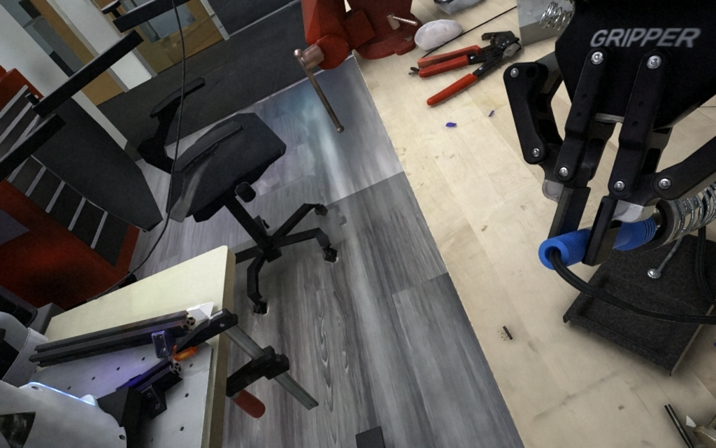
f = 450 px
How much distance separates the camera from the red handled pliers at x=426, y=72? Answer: 0.762 m.
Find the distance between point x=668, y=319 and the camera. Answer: 0.203 m.
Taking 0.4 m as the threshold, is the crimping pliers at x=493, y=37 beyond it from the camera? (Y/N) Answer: Y.
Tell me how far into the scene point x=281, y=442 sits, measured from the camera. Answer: 1.456 m.
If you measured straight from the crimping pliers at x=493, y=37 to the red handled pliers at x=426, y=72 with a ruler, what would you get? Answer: 0.124 m.
